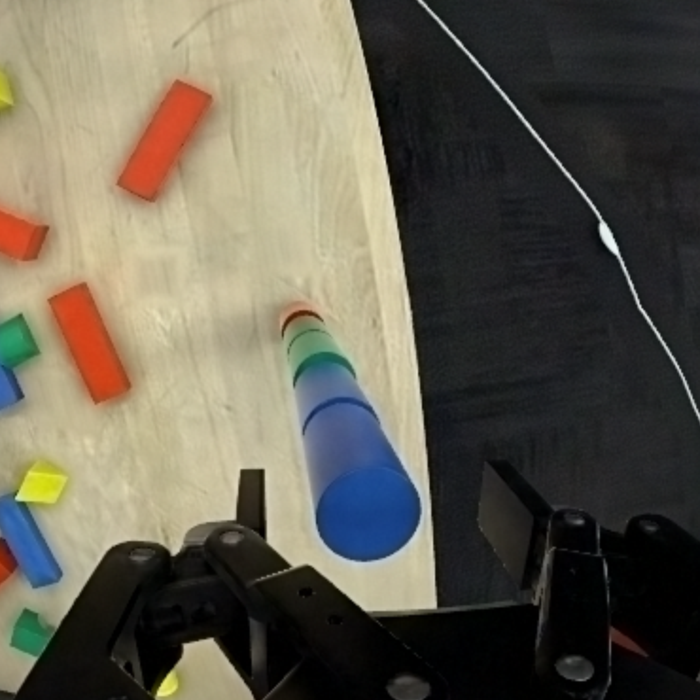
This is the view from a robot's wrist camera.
Point [617, 525] appears at a camera distance of 61.4 in.
Checking point [227, 477] against point [345, 627], the farther from the camera turns out to be point [227, 477].
The distance between the lens and the red plank block at pixel [78, 305] is 15.8 in.
The camera sees point [464, 473] at a depth of 57.3 in.
Point [441, 595] and the red plank block at pixel [78, 305] sit about 55.3 in from each other.
Checking point [197, 12] against point [553, 502], the farther from the camera turns out to be point [553, 502].
